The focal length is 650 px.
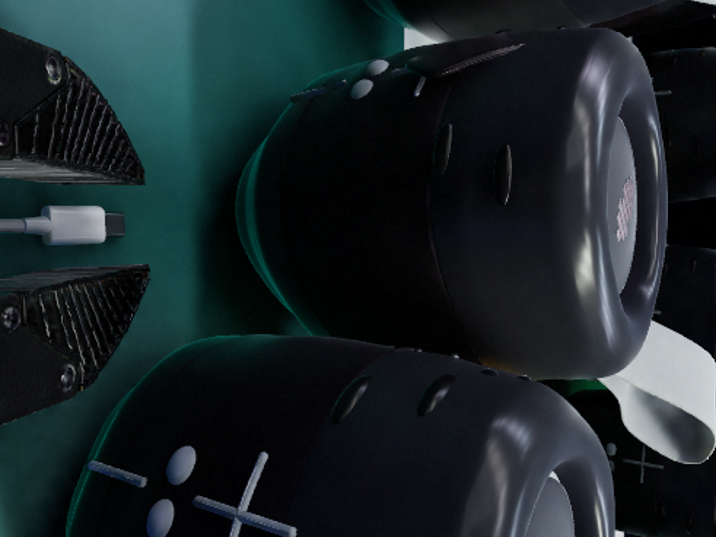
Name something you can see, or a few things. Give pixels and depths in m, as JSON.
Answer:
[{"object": "black speaker", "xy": [381, 167], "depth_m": 0.194}, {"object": "white cable plug", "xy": [88, 231], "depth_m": 0.199}]

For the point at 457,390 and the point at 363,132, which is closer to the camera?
the point at 457,390

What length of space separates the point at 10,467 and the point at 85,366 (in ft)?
0.19

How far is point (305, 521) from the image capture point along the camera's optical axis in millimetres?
133

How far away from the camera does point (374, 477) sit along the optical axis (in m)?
0.13

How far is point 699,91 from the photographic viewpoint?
0.46 m

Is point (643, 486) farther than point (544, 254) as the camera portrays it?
Yes

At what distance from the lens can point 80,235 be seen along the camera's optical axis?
0.647ft

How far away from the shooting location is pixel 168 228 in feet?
0.76

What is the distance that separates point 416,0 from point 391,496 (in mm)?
234

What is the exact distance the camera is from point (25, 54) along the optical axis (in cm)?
13.1

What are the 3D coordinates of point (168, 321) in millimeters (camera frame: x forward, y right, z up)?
(232, -68, -19)

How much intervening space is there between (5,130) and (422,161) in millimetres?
106

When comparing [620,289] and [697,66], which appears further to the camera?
[697,66]

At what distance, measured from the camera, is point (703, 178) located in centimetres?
47.8

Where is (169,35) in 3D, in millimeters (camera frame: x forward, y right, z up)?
(230, -67, 83)

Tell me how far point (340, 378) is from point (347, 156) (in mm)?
76

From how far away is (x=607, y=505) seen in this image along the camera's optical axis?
0.18 m
